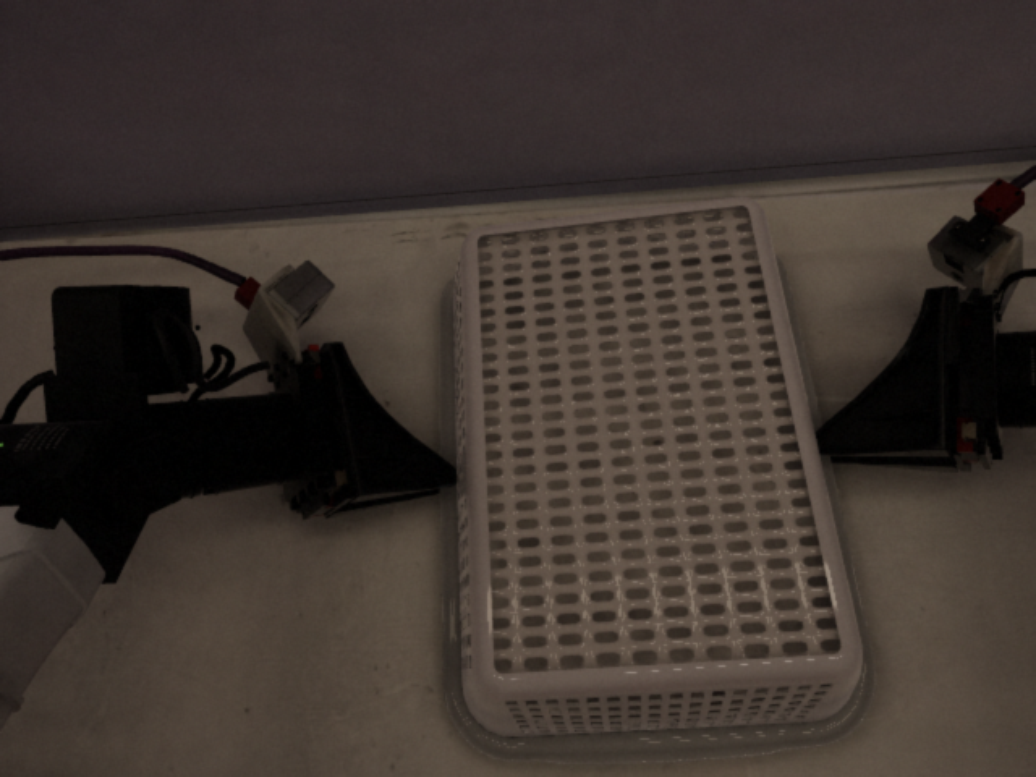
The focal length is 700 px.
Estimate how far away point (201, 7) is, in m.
0.420
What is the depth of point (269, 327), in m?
0.441
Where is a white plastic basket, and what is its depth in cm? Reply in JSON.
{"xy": [701, 740], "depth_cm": 42.2}
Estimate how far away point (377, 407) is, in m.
0.452
